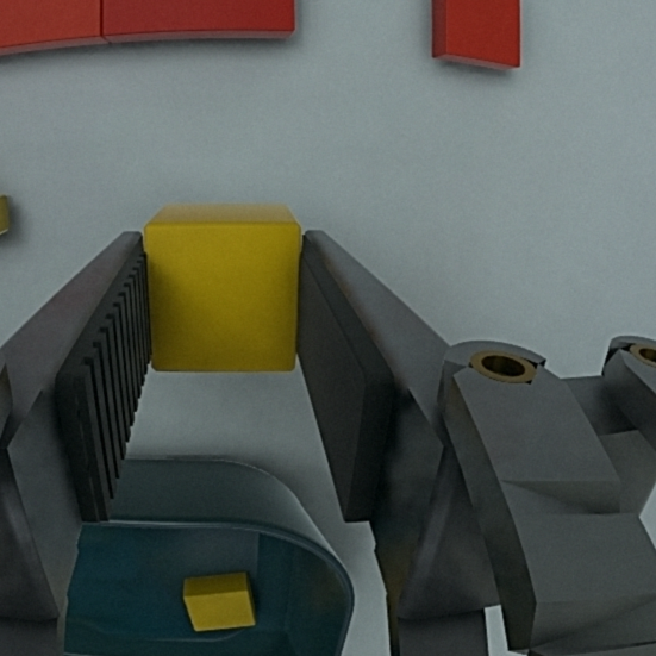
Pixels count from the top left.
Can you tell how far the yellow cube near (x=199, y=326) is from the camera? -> 9.6 cm, roughly.
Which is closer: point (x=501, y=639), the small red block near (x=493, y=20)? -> That would be the small red block near (x=493, y=20).
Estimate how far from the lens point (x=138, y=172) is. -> It's about 15.9 cm away.
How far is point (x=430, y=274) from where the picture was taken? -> I'd say 19.2 cm.
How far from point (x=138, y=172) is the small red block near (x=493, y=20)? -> Around 13.1 cm.
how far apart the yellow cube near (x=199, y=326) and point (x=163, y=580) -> It's about 18.0 cm.
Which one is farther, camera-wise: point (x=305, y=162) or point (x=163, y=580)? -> Point (x=163, y=580) is further.
